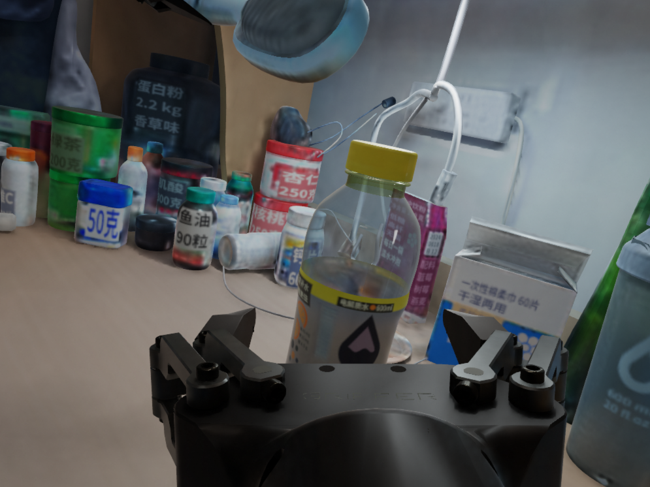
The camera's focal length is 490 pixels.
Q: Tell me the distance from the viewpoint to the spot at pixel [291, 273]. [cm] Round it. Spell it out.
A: sixty-eight centimetres
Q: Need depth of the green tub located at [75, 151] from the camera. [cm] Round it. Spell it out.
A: sixty-nine centimetres
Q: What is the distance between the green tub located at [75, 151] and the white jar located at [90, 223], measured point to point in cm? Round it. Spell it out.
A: eleven centimetres
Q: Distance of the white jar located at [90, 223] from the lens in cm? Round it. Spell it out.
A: sixty-eight centimetres
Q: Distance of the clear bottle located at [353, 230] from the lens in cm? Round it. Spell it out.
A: twenty-seven centimetres
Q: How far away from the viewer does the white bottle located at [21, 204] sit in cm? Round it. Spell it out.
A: seventy centimetres
